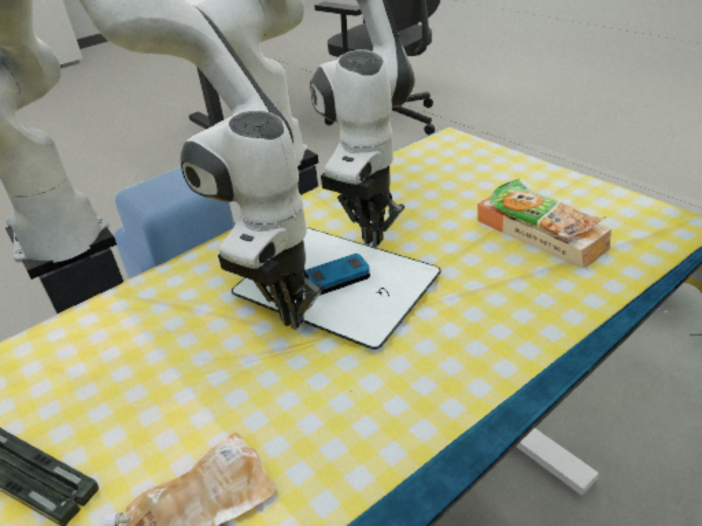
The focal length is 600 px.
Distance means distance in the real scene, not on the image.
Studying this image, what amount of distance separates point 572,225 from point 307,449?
1.976 feet

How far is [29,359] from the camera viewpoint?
3.200 feet

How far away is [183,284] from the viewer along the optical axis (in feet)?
3.62

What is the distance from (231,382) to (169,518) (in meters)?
0.23

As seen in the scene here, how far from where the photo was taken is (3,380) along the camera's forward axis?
94.3 cm

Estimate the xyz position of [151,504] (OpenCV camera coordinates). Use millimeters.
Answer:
(-240, 291, 725)

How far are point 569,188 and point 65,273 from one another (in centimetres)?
103.7

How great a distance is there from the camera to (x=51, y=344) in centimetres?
100.1

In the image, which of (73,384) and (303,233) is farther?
(73,384)

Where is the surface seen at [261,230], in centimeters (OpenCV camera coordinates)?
(-12.2, -4.4, 81.9)

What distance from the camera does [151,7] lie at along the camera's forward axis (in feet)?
2.50

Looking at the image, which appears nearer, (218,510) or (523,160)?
(218,510)

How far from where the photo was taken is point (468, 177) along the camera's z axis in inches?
52.48

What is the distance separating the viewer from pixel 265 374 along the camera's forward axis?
2.973 feet

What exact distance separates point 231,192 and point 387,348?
0.34m

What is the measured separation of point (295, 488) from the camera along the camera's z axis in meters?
0.75

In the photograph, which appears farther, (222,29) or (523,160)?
(523,160)
